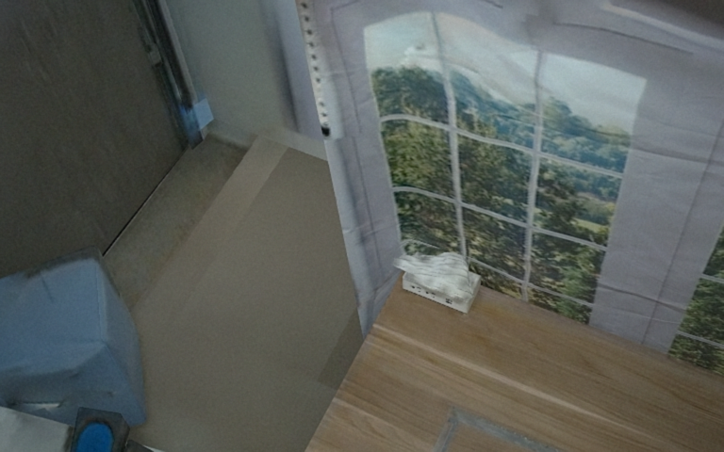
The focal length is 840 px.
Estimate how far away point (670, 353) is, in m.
1.571
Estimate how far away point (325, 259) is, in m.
2.762
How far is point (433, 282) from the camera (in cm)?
162.1
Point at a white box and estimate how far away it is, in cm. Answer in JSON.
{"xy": [442, 298], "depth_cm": 163.2}
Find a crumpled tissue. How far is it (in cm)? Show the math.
Location: (447, 266)
Opposite edges: (400, 256), (469, 279)
Span in the image = √((469 − 400)² + (279 − 256)²) = 73 px
True span ≈ 14.6 cm
Distance from the camera = focal length × true span / span in the image = 840 × 14.6 / 73 = 168.0 cm
